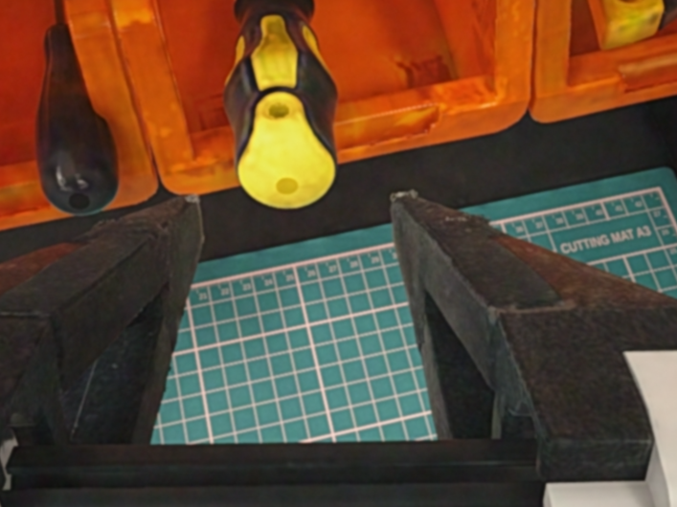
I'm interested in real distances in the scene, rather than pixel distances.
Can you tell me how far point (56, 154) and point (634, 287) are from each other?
0.450 ft

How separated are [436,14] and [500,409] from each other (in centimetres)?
21.1

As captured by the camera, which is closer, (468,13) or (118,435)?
(118,435)

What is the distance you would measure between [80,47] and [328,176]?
66mm

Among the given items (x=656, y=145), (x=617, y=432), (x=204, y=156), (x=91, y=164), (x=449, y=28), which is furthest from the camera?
(x=656, y=145)

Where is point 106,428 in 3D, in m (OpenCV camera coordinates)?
(-0.037, 0.028, 0.130)

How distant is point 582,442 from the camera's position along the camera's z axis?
8.0 cm

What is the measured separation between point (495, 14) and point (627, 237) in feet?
0.633

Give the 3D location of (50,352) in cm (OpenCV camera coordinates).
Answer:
(-3.4, 1.2, 9.5)

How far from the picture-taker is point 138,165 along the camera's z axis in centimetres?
21.5

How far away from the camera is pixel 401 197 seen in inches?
6.39

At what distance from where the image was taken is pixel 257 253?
1.242 ft

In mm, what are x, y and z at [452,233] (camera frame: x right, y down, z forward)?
(19, -3, 135)

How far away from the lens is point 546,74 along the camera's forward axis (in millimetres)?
224

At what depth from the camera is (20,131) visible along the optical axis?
262 millimetres

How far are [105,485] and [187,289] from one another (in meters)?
0.071

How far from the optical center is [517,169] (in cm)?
40.2

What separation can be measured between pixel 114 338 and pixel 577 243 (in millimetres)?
302

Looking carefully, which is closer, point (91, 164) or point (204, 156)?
point (91, 164)

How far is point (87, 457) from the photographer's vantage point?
0.092m

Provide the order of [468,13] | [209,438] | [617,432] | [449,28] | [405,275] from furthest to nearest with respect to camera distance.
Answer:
[209,438], [449,28], [468,13], [405,275], [617,432]

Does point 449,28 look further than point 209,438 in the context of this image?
No

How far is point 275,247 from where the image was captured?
0.383 m
